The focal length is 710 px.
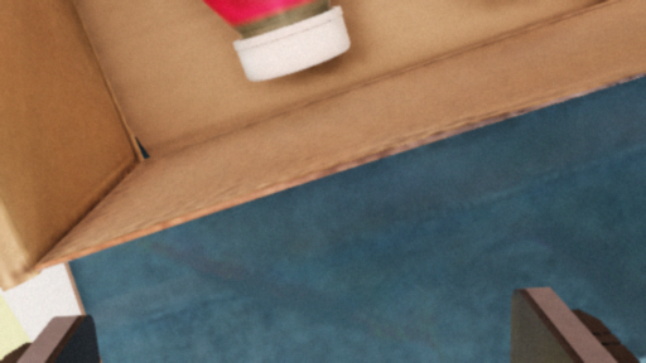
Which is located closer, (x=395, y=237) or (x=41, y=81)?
(x=41, y=81)

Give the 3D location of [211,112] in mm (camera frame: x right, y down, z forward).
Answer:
(-48, -29, 303)

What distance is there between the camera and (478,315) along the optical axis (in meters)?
0.336

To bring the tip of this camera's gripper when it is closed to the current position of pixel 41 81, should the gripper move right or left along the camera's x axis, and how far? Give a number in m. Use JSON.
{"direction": "left", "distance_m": 0.090}

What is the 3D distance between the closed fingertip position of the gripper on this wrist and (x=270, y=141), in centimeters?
10.7

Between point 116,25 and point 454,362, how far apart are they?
217 mm

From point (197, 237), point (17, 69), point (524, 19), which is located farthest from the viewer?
point (197, 237)

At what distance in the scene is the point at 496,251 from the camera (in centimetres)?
32.8

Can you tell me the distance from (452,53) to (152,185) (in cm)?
13.7

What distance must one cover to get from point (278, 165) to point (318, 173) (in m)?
0.024

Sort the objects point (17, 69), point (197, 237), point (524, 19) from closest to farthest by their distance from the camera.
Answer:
point (17, 69), point (524, 19), point (197, 237)

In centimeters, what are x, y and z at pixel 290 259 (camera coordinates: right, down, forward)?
(-1.5, 3.5, 32.5)

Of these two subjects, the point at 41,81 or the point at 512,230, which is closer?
the point at 41,81

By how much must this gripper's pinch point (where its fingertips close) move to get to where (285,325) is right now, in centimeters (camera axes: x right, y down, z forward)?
(-1.4, 3.6, 18.1)

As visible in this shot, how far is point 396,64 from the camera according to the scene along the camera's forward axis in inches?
11.81

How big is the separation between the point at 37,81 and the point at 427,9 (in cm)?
15.5

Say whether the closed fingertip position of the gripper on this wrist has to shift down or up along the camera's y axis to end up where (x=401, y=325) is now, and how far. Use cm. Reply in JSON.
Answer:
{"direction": "down", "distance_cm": 3.6}

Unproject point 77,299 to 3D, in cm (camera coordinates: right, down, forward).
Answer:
(-11.1, 5.4, 32.3)

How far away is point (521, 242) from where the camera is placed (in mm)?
327

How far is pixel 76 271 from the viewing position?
32.3 cm

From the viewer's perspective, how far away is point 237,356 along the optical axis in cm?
33.7

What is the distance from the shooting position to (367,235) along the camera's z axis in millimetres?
323

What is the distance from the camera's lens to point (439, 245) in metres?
0.326

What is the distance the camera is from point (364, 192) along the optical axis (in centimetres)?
31.8

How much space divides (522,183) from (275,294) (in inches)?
4.86

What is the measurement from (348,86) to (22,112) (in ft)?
0.442

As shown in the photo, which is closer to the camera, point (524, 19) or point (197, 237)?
point (524, 19)
